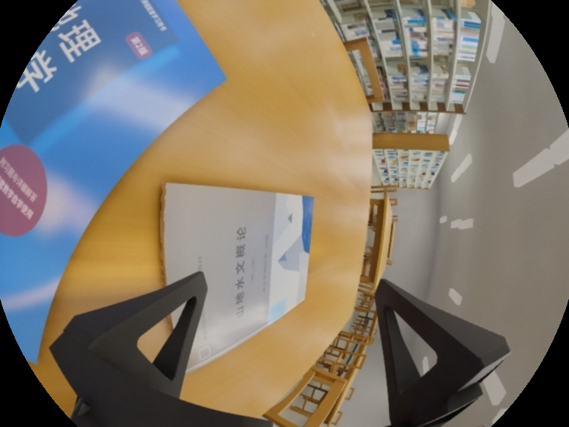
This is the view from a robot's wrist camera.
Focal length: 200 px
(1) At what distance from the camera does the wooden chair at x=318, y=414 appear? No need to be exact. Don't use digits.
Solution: Forty-eight centimetres
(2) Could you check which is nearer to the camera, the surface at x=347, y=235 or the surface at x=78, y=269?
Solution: The surface at x=78, y=269
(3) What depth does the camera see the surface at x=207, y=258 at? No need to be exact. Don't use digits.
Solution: Eighteen centimetres
